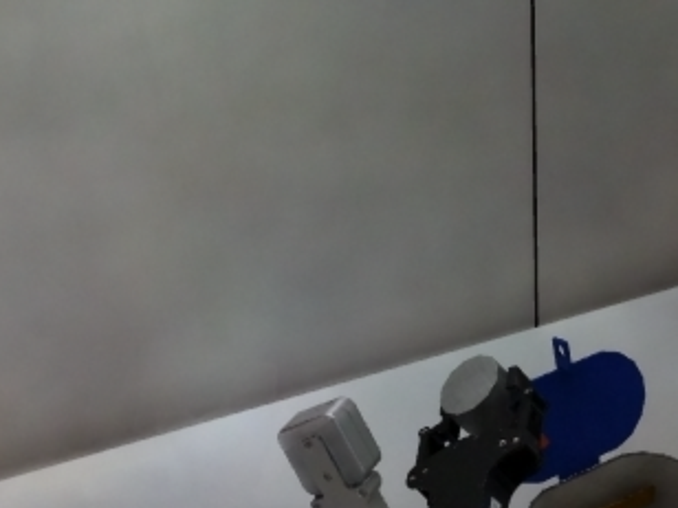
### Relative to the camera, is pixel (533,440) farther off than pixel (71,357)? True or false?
False.

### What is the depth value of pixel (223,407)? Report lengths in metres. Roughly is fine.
Approximately 1.4 m.

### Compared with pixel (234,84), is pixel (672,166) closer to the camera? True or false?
False.

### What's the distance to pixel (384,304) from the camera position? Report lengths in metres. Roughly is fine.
Approximately 1.4 m.

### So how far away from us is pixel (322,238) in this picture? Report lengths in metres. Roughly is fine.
Approximately 1.3 m.

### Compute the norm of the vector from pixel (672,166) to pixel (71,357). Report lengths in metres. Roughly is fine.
Approximately 0.7 m.

